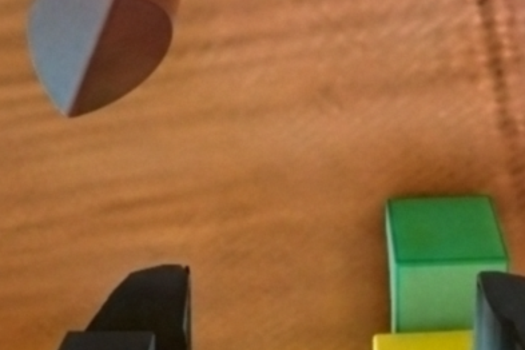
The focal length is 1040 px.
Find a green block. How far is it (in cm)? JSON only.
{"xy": [454, 237], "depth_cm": 27.5}
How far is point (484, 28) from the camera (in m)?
0.269
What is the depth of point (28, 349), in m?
0.321
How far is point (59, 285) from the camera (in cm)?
30.9
